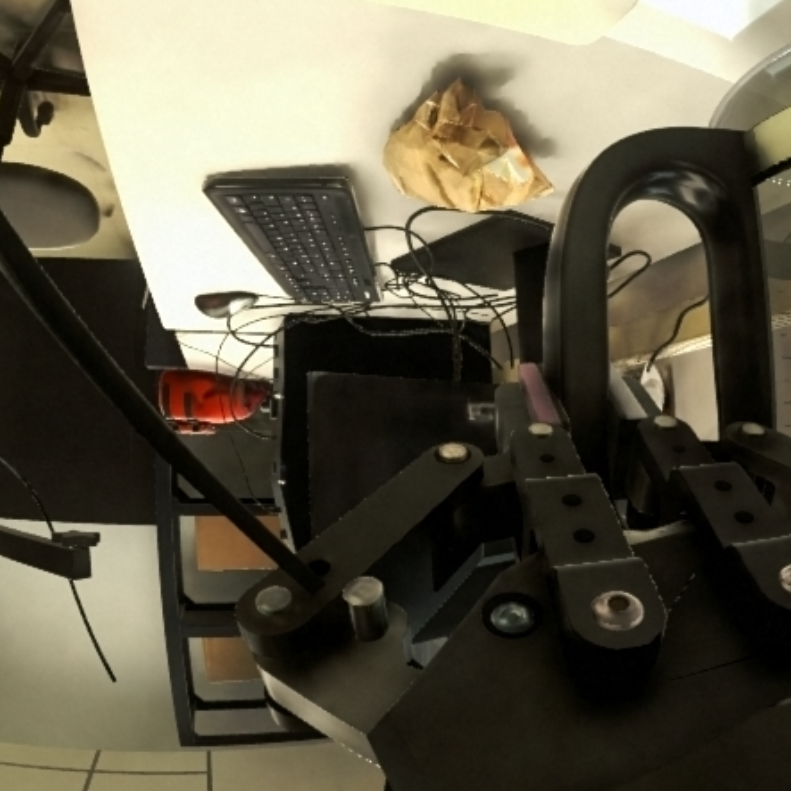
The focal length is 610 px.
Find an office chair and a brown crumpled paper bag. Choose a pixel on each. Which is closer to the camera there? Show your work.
Office chair: pixel (54, 211), depth ≈ 107.5 cm
Brown crumpled paper bag: pixel (481, 152), depth ≈ 42.1 cm
Comparison: 42.1 < 107.5
Closer to the camera: brown crumpled paper bag
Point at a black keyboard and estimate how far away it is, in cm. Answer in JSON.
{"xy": [306, 227], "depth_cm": 66.3}
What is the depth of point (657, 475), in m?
0.108
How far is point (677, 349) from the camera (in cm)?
86.6
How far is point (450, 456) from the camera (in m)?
0.114
